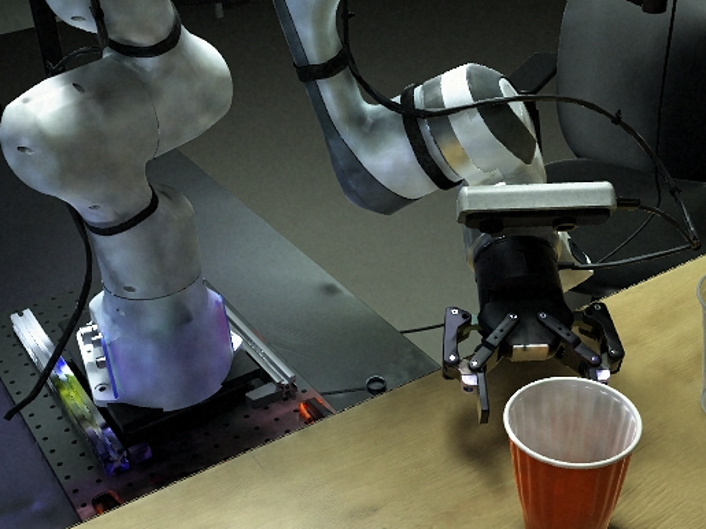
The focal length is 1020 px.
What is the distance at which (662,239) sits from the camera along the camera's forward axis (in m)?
1.918

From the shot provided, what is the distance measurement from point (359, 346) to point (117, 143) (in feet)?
1.511

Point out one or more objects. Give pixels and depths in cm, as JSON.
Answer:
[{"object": "orange cup", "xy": [592, 447], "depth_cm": 80.4}]

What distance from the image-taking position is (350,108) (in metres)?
0.931

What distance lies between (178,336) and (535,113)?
53.50 inches

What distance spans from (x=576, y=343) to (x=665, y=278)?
284 millimetres

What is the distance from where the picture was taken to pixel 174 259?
3.534 ft

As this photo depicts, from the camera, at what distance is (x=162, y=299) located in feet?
3.582

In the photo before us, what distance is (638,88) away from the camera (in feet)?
7.009

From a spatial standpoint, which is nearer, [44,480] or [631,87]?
[44,480]

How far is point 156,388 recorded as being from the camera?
3.740 ft

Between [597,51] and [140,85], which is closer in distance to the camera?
[140,85]

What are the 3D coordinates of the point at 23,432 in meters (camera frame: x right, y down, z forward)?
(-0.381, 0.195, 1.195)

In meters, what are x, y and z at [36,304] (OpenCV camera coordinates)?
(-0.433, 0.055, 1.406)

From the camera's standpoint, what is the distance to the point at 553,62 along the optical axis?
2.263 m

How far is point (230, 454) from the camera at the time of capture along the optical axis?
1130 millimetres

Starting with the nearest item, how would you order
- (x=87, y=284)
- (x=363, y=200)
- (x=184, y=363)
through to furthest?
1. (x=363, y=200)
2. (x=87, y=284)
3. (x=184, y=363)

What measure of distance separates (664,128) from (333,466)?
4.923 feet
